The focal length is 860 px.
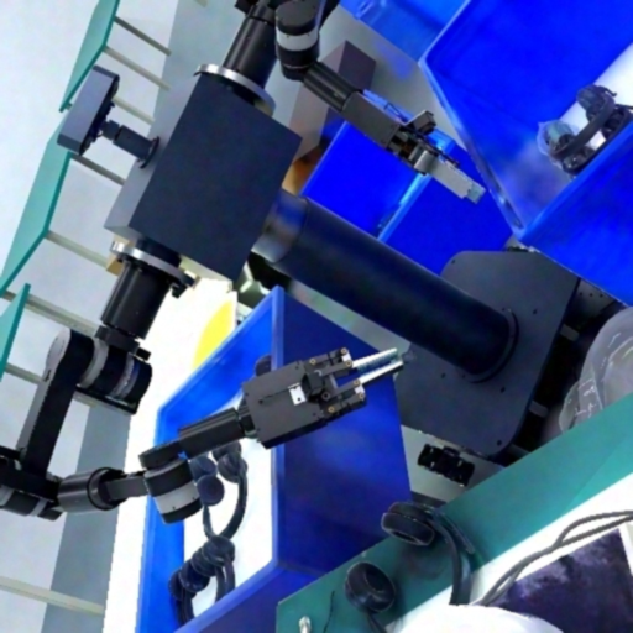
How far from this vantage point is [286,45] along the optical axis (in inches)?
49.31

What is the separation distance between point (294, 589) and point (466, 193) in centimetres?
79.2

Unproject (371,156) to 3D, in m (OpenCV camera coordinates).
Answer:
(0.194, -0.565, 3.035)

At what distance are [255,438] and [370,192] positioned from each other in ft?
4.752

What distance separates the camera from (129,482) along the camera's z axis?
1.250 meters

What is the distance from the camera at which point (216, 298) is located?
294.3cm

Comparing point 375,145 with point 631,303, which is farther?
point 375,145

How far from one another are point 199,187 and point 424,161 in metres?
0.532

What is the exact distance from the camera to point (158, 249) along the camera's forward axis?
1560mm

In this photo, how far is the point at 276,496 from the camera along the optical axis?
155.9cm

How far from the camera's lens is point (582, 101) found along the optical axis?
1798 mm

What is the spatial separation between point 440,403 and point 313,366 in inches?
34.78

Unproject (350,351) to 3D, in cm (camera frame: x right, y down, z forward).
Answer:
(7.9, 8.2, 200.4)

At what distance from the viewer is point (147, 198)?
1.498 metres

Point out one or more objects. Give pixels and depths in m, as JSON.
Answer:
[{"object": "black headphones", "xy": [414, 517], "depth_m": 1.099}, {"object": "headset", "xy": [221, 552], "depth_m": 1.736}]

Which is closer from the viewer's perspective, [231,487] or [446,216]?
[231,487]

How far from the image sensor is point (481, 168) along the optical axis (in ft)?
4.744

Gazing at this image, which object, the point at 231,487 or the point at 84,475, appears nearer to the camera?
the point at 84,475
